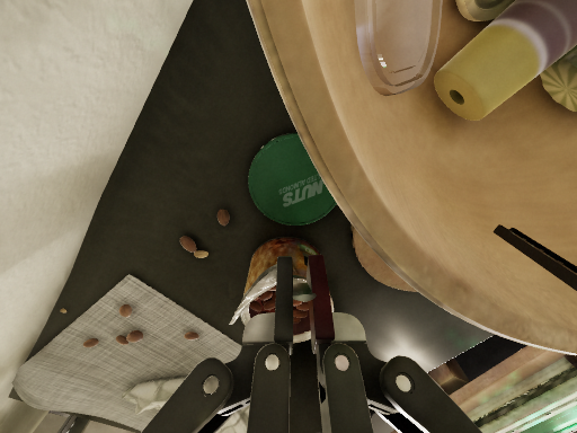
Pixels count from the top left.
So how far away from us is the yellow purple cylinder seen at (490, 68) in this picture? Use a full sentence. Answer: In this image, the depth of the yellow purple cylinder seen at (490, 68) is roughly 4.7 inches.
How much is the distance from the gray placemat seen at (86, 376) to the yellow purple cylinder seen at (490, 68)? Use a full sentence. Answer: A straight line from the gray placemat seen at (86, 376) to the yellow purple cylinder seen at (490, 68) would be 22.6 inches long.
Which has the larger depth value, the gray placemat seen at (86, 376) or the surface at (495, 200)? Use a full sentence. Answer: Of the gray placemat seen at (86, 376) and the surface at (495, 200), the one with the larger depth is the gray placemat seen at (86, 376).
